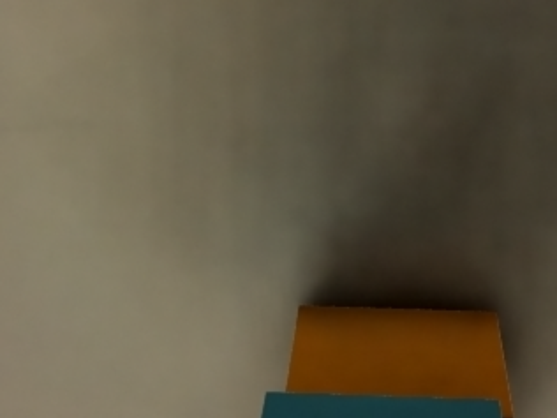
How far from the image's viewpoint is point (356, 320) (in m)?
0.245

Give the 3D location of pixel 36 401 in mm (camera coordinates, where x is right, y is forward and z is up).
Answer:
(-51, 265, -41)

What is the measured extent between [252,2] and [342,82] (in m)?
0.022

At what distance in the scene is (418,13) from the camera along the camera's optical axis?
0.743 feet

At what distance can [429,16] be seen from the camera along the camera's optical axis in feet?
0.743

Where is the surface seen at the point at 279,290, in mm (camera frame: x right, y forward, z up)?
(0, 250, -16)

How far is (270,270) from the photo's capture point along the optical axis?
0.816 ft

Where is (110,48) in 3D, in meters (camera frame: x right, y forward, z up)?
(-0.031, 0.234, 0.030)

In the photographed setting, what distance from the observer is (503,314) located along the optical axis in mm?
248

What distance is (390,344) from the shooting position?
0.235 m

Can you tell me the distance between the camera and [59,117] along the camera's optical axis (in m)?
0.240

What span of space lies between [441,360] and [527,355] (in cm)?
3.0

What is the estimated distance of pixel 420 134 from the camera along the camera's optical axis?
23.5cm

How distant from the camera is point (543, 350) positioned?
0.250 m
